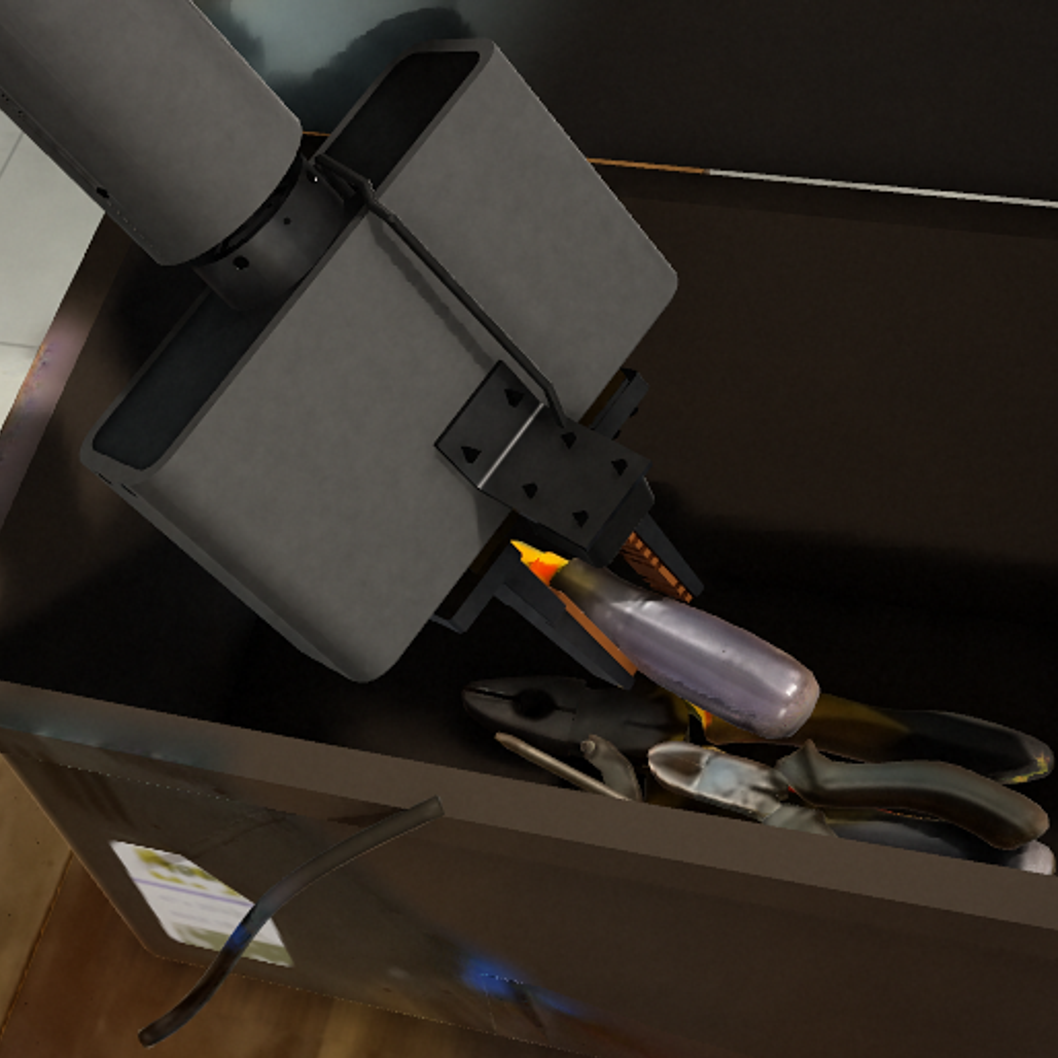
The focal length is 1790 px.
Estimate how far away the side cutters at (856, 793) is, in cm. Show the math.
True size ≈ 12.8 cm
Endpoints: (648, 758), (1049, 826)
Apparent size = √((1049 - 648)² + (826 - 758)²) = 407 px
Depth = focal length · true size / apparent size = 1790 · 12.8 / 407 = 56.3 cm
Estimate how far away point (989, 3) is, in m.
0.447
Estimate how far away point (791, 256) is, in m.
0.539
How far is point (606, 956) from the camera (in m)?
0.505
